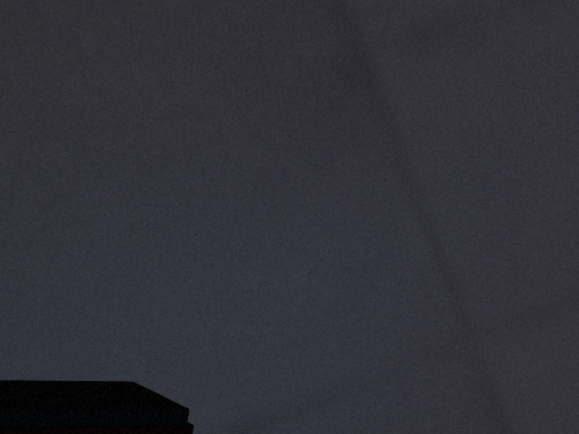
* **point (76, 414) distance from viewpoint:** 0.32m
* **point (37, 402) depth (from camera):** 0.32m
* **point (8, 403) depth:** 0.32m
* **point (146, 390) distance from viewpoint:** 0.35m
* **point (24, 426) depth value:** 0.31m
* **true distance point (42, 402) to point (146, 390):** 0.03m
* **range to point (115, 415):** 0.33m
